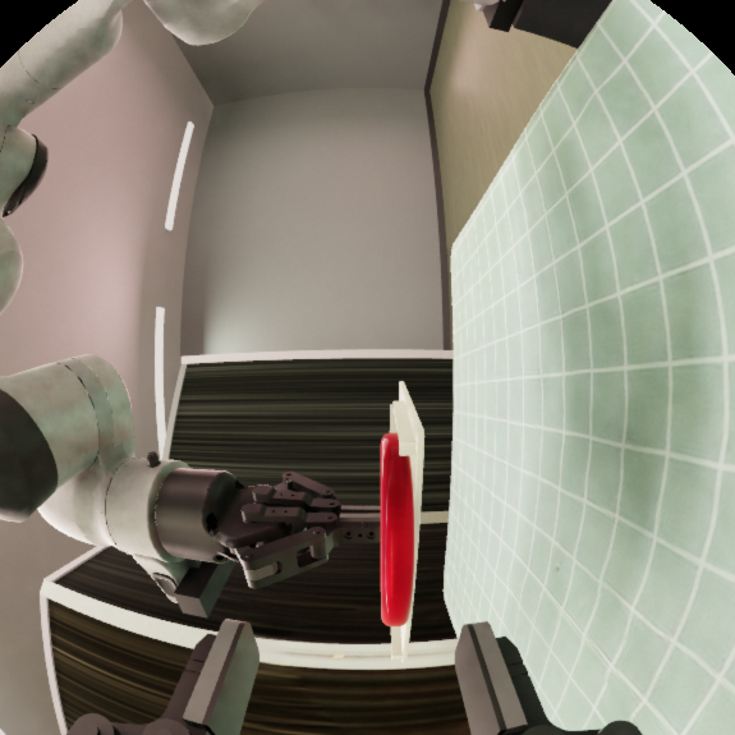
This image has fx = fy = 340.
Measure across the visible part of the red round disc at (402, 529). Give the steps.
True size ≈ 1.3 cm
Edge pixels: (381, 529), (415, 529)
Apparent size = 415 − 381 = 34 px
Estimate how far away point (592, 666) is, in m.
0.157
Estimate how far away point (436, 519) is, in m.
1.167
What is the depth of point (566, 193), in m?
0.201
